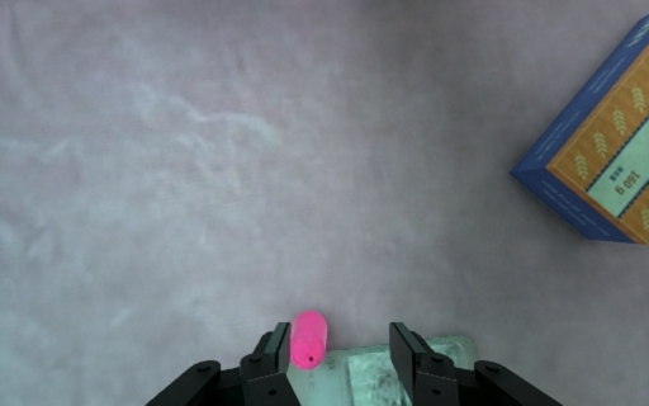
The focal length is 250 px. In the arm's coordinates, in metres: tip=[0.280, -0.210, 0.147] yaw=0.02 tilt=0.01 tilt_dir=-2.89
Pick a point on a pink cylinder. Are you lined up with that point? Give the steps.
Pink cylinder: pixel (311, 348)
Where the gripper would land: (335, 296)
Gap right in the picture: about -0.020 m
Gap up in the picture: about -0.027 m
Picture right, in the arm's axes = (cos(yaw), sin(yaw)) = (cos(0.02), sin(0.02)) = (1.000, 0.020)
Picture up, in the arm's axes = (-sin(yaw), cos(yaw)) = (-0.020, 1.000)
Move = gap right * picture right + gap up * picture up = -0.020 * (1.000, 0.020) + (-0.027) * (-0.020, 1.000) = (-0.019, -0.027) m
New position = tip + move = (0.280, -0.210) + (-0.019, -0.027) = (0.261, -0.237) m
Length of the move = sqrt((-0.019)^2 + (-0.027)^2) = 0.033 m
Lined up (within 0.02 m)? 0.033 >= 0.02, so no
